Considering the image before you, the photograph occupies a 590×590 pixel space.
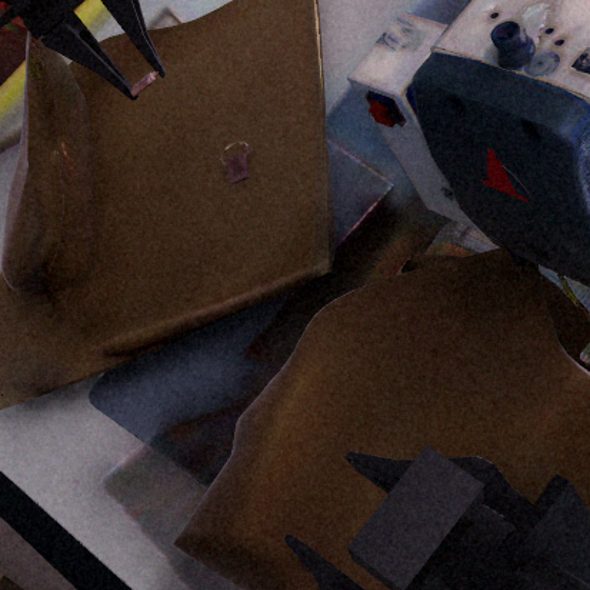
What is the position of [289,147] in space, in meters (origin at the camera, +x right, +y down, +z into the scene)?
(-0.005, -0.115, 1.098)

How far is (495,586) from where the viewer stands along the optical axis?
47.1 centimetres

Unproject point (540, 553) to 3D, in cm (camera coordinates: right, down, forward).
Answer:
(8.7, 9.3, 51.4)

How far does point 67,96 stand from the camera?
119.4 cm

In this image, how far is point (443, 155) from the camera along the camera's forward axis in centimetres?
75.5

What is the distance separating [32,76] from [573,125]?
0.607 metres

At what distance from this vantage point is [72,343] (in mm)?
1058

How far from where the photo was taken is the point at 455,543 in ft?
1.468

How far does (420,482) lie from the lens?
451 mm

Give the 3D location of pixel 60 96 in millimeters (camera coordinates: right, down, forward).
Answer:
(-199, -169, 1179)

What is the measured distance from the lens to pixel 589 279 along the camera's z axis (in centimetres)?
76.6

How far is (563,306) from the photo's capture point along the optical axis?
3.005 feet

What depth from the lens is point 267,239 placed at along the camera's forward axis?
3.400 feet
